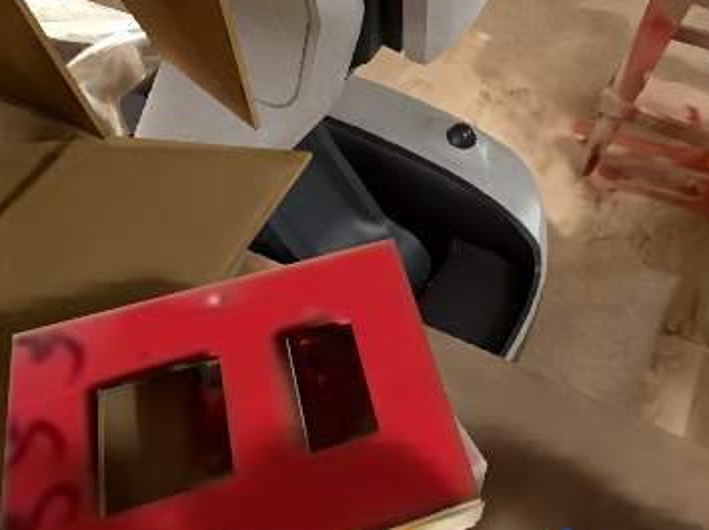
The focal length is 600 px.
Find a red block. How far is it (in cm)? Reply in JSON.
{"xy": [151, 463], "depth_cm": 18.5}
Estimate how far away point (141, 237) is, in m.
0.319
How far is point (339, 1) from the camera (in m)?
0.400
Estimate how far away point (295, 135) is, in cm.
54.6
